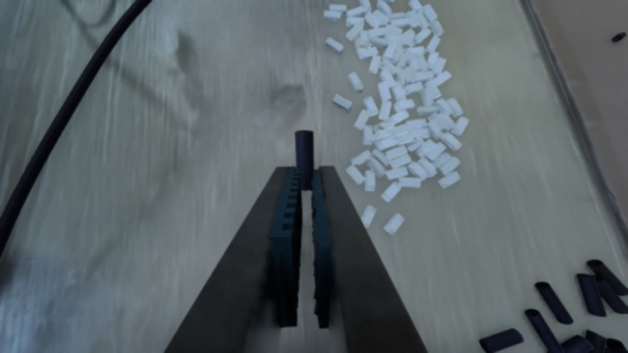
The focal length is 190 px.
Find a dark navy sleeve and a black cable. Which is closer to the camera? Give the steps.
Dark navy sleeve: pixel (303, 141), depth ≈ 6.1 cm
Black cable: pixel (84, 78), depth ≈ 12.5 cm
Depths: 6.1 < 12.5
Closer: dark navy sleeve
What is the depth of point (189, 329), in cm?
2.0
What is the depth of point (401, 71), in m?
0.133
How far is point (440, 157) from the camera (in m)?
0.122
